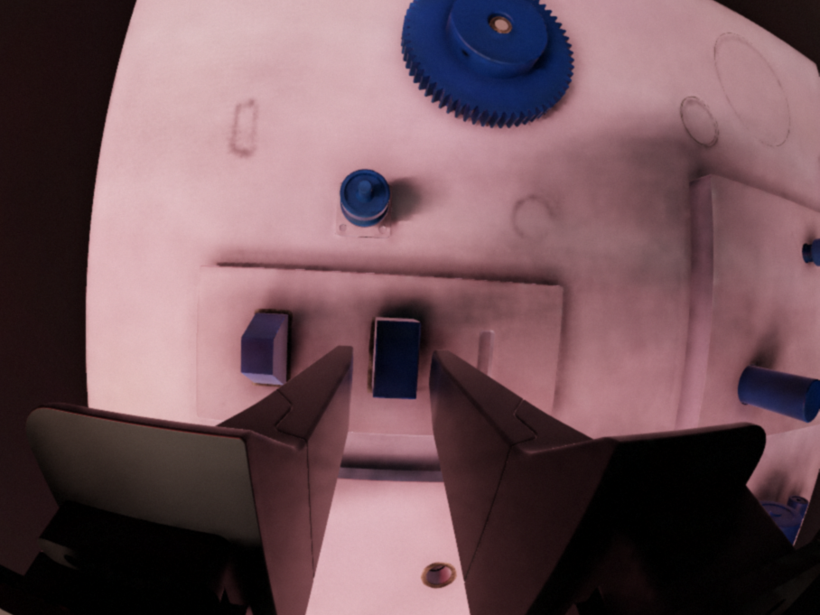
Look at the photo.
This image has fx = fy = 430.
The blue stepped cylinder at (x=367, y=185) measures 13 millimeters across.
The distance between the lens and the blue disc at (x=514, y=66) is 114 millimeters.
